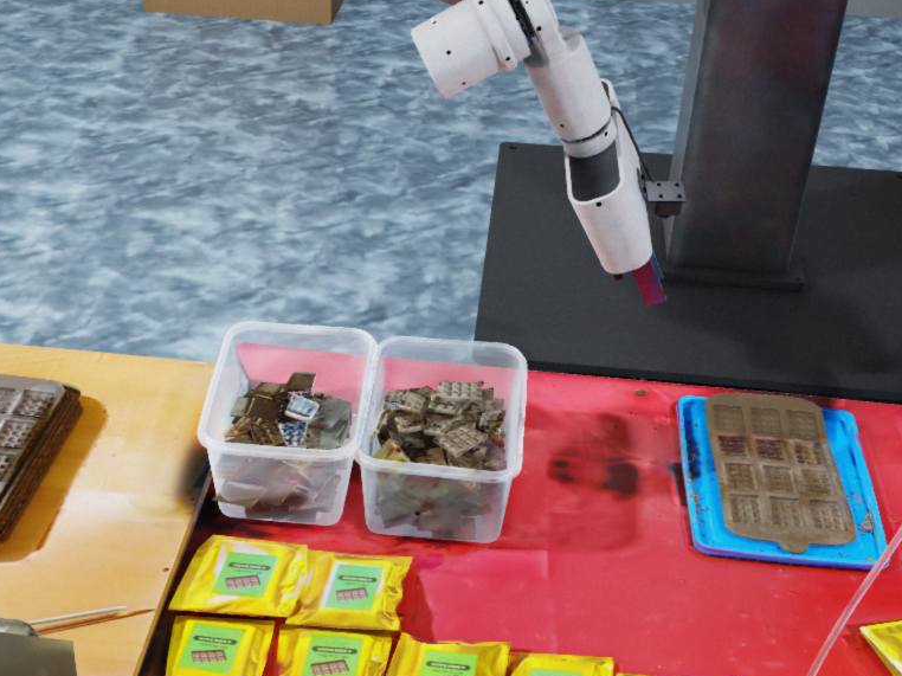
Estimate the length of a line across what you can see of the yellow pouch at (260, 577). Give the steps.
Actual span ≈ 9.4 cm
Endpoints: (186, 571), (304, 582)
Apparent span = √((304 − 186)² + (582 − 571)²) = 119 px
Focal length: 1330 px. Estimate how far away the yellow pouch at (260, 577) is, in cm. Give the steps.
Distance from the camera = focal length × actual span ÷ apparent span = 1330 × 9.4 ÷ 119 = 105.1 cm
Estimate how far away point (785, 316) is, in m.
1.492
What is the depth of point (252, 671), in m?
0.967
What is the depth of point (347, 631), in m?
1.008
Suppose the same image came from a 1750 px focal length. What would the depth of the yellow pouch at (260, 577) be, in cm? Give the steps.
Distance from the camera = focal length × actual span ÷ apparent span = 1750 × 9.4 ÷ 119 = 138.2 cm
